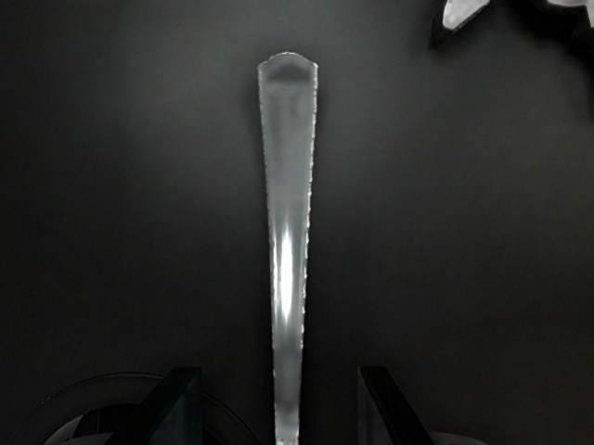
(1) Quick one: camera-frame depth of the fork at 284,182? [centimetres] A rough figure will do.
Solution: about 10 cm
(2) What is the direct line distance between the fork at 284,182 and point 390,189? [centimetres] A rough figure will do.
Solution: about 3 cm
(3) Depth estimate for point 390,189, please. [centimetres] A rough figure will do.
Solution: about 11 cm
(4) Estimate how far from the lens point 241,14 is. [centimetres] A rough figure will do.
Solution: about 11 cm
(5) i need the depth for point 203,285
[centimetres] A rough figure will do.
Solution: about 11 cm
